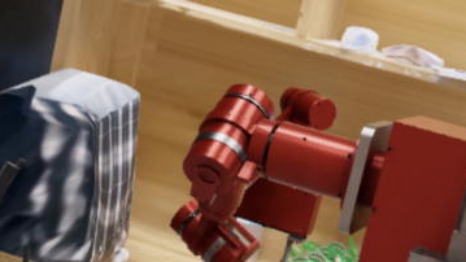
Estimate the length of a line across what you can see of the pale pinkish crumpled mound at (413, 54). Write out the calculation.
Physical size ~ 10.8 cm
Edge pixels: (387, 47), (443, 63)
Apparent size = sqrt((443 - 387)**2 + (63 - 47)**2) = 58 px
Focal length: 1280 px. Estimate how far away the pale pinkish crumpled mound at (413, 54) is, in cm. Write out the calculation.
Distance from the camera = focal length * physical size / apparent size = 1280 * 10.8 / 58 = 238.3 cm
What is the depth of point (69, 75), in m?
2.266
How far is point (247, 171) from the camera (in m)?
1.684
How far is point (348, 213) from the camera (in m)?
1.629
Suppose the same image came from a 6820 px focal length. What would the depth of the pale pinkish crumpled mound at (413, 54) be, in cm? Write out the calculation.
Distance from the camera = focal length * physical size / apparent size = 6820 * 10.8 / 58 = 1269.9 cm
